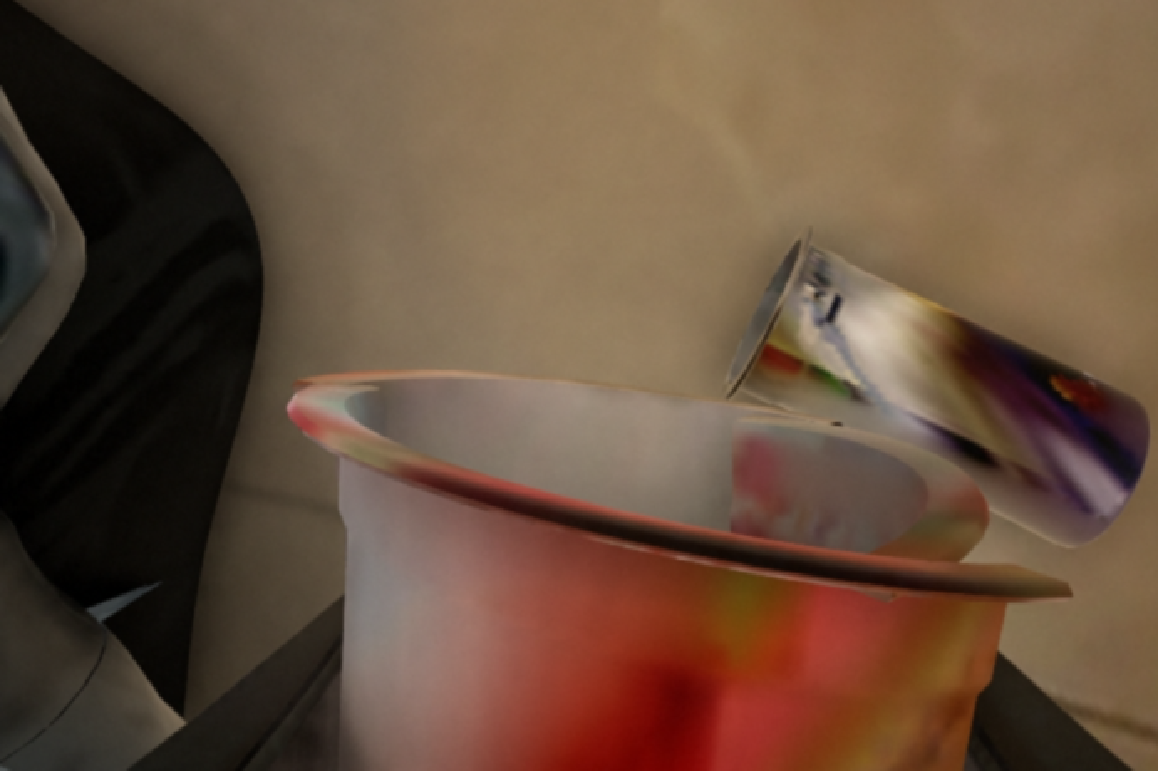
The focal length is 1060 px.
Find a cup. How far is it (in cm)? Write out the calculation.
Location: (1064, 419)
Edges: (757, 306), (1132, 493)
Size in the image = √((1132 - 757)² + (493 - 306)²) = 419 px
Physical size ≈ 9.1 cm
Depth = focal length × physical size / size in the image = 1060 × 9.1 / 419 = 23.0 cm
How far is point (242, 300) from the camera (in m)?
0.25
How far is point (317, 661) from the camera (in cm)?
8.1
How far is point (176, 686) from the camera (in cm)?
25.5
